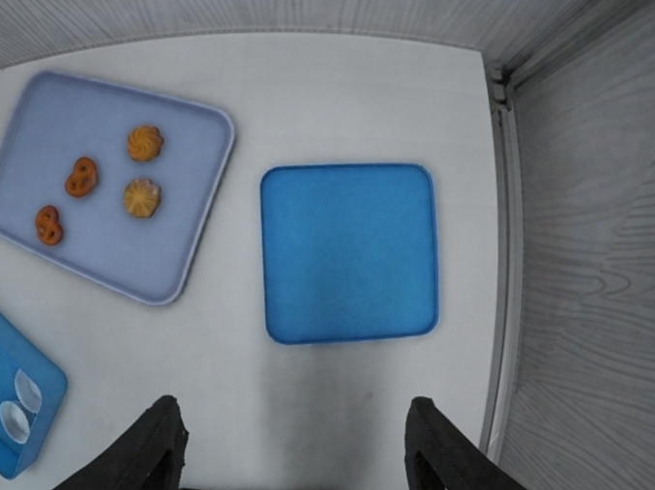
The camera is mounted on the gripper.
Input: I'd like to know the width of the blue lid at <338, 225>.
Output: Just about 19 cm.
